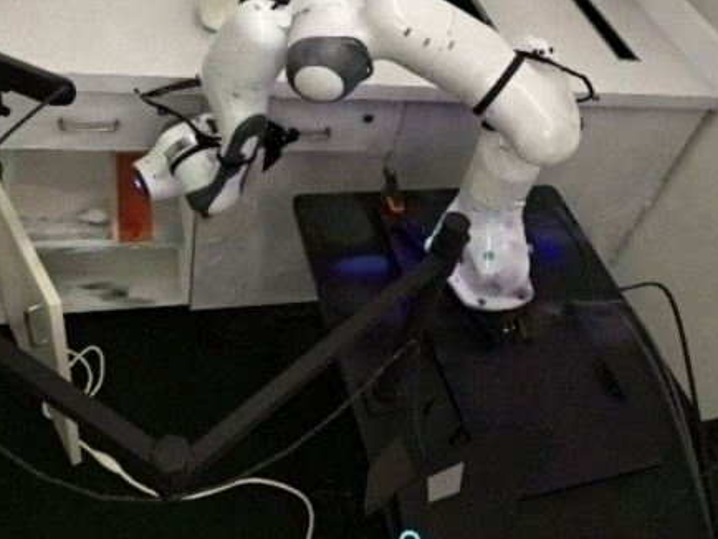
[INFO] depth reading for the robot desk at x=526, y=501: 1.07 metres
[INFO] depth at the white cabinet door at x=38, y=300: 1.30 metres
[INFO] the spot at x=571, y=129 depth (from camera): 0.99 metres
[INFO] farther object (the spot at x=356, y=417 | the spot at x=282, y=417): the spot at x=282, y=417
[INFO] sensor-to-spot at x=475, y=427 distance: 1.12 metres
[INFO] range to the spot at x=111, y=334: 1.98 metres
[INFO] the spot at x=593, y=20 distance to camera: 1.96 metres
